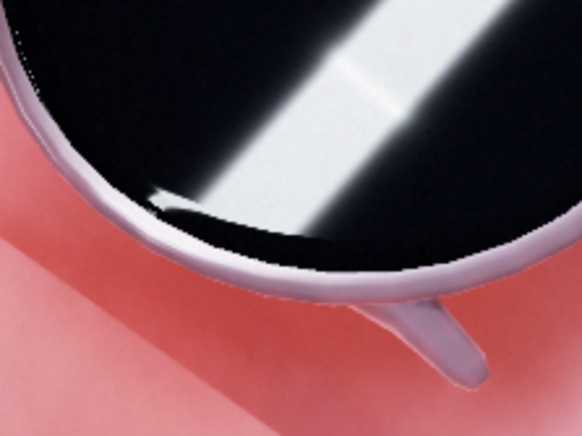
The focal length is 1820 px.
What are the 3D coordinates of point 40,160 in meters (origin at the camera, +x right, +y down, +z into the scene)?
(-0.017, -0.004, 0.124)

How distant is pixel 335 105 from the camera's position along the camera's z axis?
10.1cm

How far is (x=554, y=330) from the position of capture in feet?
0.389

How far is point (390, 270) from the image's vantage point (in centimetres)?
9.9

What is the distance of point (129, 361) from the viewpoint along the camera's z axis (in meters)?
0.109

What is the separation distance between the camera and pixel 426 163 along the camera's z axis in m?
0.100

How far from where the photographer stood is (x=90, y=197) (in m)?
0.101

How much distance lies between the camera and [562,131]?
0.326 feet

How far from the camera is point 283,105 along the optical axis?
101mm

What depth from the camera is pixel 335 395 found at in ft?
0.388
